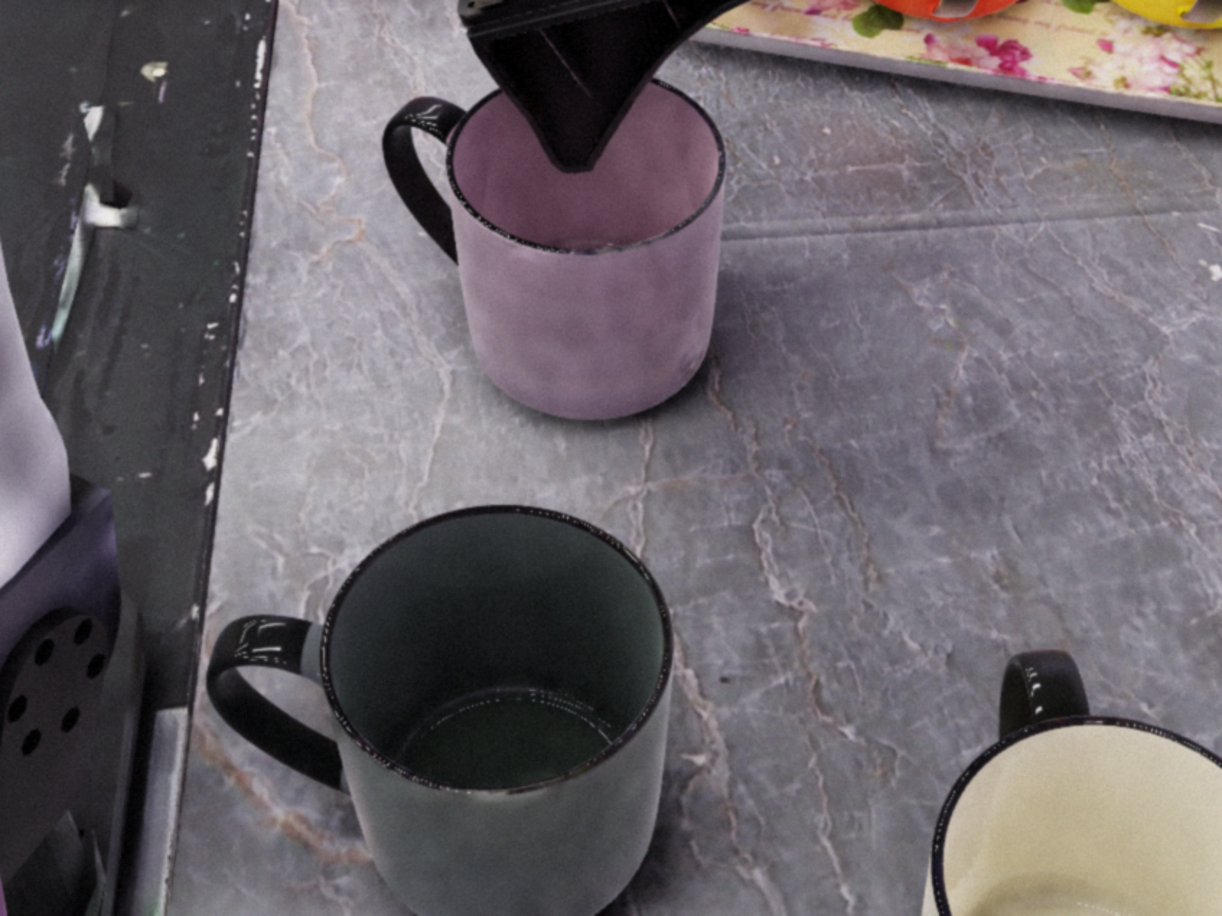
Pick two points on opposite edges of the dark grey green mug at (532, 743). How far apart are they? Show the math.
Physical size ≈ 11.2 cm
Edges: (357, 565), (644, 856)
Size in the image = √((644 − 357)² + (856 − 565)²) = 409 px
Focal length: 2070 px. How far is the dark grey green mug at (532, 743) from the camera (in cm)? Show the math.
Depth = focal length × physical size / size in the image = 2070 × 11.2 / 409 = 56.7 cm
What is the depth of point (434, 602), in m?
0.581
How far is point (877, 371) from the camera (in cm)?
71.5
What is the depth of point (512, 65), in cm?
64.5
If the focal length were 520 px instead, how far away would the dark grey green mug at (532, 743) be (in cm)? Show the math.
Depth = focal length × physical size / size in the image = 520 × 11.2 / 409 = 14.2 cm
